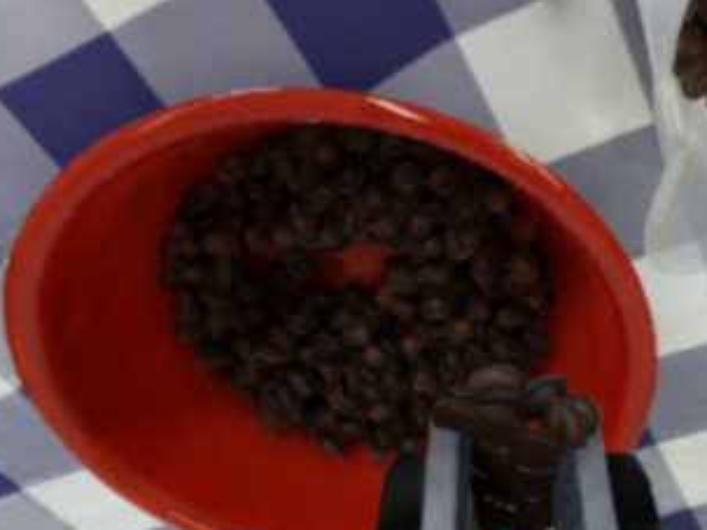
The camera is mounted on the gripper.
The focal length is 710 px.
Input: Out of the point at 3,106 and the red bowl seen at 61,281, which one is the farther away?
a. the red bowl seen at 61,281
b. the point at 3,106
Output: b.
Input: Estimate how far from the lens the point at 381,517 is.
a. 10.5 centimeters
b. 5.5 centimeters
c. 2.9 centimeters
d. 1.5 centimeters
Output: a.
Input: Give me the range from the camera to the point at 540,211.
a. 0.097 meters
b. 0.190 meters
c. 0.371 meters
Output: b.
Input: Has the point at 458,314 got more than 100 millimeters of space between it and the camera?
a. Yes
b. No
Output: a.
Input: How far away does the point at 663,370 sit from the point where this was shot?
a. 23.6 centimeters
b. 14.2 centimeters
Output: a.
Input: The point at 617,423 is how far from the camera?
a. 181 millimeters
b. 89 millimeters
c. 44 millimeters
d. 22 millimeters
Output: a.
